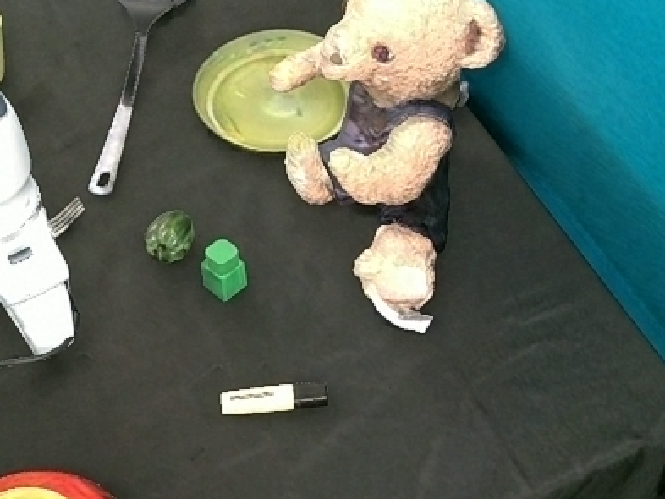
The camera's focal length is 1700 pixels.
### From where this photo was taken, how far away is the beige teddy bear at <418, 31>? Tell me briefly.
1.64 m from the camera.

### For this image, determine the depth of the yellow highlighter at <266, 394>. Answer in a sentence.
I'd estimate 1.62 m.

### If I drew a straight line from the green toy block at <229, 276> to the green vegetable at <168, 232>, how long would it be? Tell me briefly.
Around 0.08 m, point to point.

### Say how far the yellow highlighter at <266, 394> is from the beige teddy bear at <418, 31>. Answer in a sentence.
The distance is about 0.38 m.

